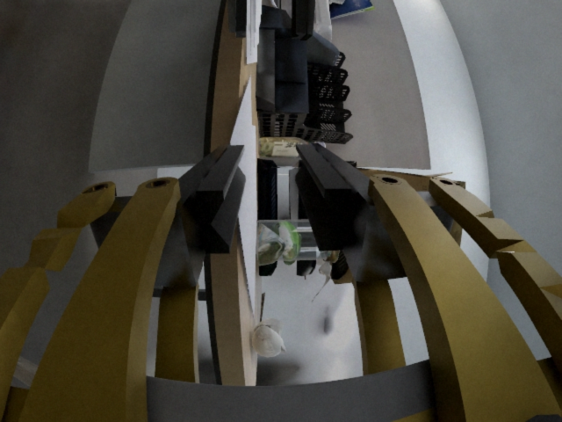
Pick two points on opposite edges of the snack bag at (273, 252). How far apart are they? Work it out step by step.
Real span ~ 6.3 cm
Edges: (258, 258), (284, 249)
Apparent span = sqrt((284 - 258)**2 + (258 - 249)**2) = 28 px
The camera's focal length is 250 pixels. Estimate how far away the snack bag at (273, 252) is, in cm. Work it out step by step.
Depth = focal length * real span / apparent span = 250 * 6.3 / 28 = 56.2 cm
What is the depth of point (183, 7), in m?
0.823
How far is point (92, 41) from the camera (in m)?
0.649
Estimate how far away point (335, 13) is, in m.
0.810
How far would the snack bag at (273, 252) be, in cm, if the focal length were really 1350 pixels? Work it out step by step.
Depth = focal length * real span / apparent span = 1350 * 6.3 / 28 = 303.8 cm
